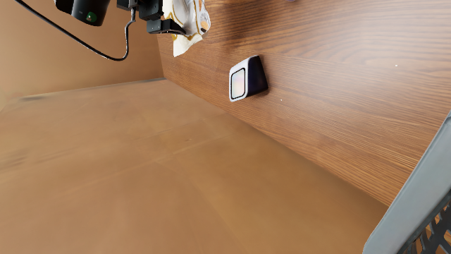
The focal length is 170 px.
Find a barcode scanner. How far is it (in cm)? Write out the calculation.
Location: (248, 71)
Endpoints: (229, 82), (264, 72)
Apparent size = √((264 - 229)² + (82 - 72)²) = 36 px
Actual size ≈ 10.5 cm
Depth = focal length · actual size / apparent size = 170 · 10.5 / 36 = 49.6 cm
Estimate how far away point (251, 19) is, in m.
0.49
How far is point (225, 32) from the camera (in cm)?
58.9
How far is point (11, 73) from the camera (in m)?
0.80
